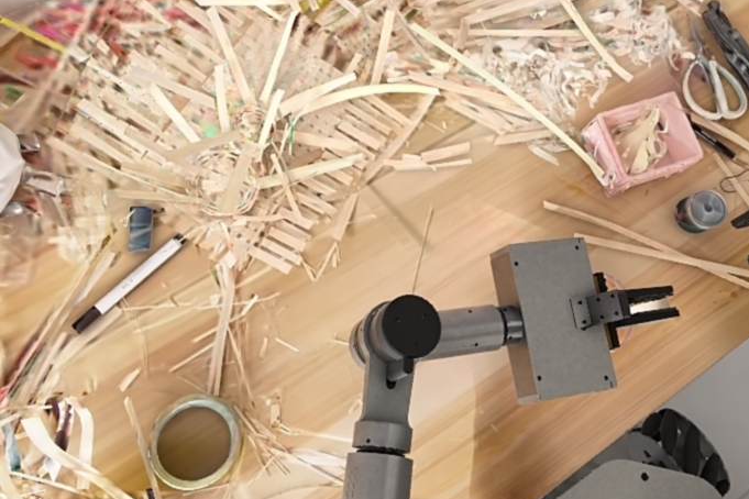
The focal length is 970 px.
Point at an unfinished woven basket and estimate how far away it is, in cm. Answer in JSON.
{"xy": [279, 111], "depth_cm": 111.3}
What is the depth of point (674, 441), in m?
1.670
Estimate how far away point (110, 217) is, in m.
1.066
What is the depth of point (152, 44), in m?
1.144
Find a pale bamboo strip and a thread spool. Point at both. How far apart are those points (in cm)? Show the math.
Pale bamboo strip: pixel (528, 107), depth ≈ 117.6 cm
Thread spool: pixel (691, 219), depth ≈ 116.7 cm
Gap in the image plane ≈ 23.7 cm
Depth gap = 117.6 - 116.7 = 0.9 cm
Straight-line distance = √(gap in the image plane² + depth gap²) = √(23.7² + 0.9²) = 23.7 cm
